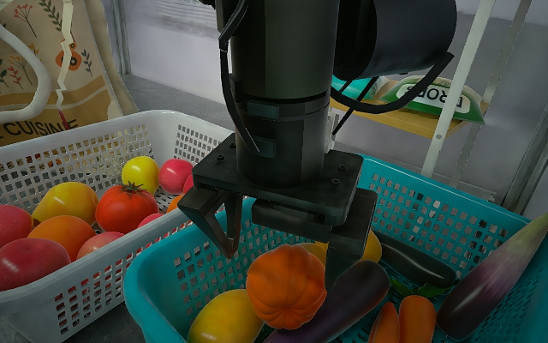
delta depth the light grey fruit basket located at <161, 136> vs the orange carrot located at <413, 321>? Report lengths in mm.
approximately 248 millimetres
distance camera the shelf rack located at <421, 120>
Report lengths in mm.
approximately 447 millimetres
Distance from camera to the dark green cucumber located at <437, 272>: does it exceed 300 millimetres?
yes
The light grey fruit basket located at <161, 136> to the orange carrot located at <413, 321>, how far? Report lengths in mm.
approximately 456 millimetres
Tell me the distance between the camera and the ribbed orange produce located at <292, 280>. Report lengths in mm.
approximately 278 millimetres
How far off is the long purple vegetable located at <458, 323> from whoever took this picture? Report lengths in mm.
approximately 334 millimetres
What depth would a depth sensor at the camera report for pixel <465, 277>? Report lengths in mm.
approximately 355 millimetres
what is distance between pixel <465, 277> and pixel <386, 278>
Report lengths in mm.
approximately 79 millimetres
